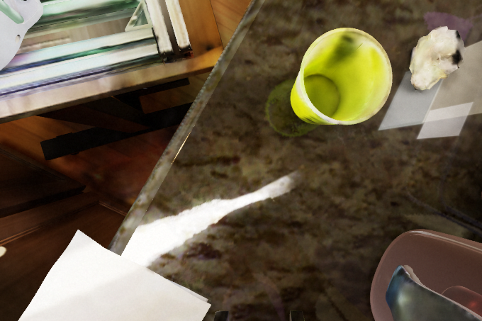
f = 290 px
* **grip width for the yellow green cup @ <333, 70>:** 8.2 centimeters
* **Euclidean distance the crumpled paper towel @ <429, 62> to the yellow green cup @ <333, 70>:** 10.6 centimeters
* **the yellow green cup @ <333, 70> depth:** 30.8 centimeters
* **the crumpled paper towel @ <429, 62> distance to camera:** 31.3 centimeters
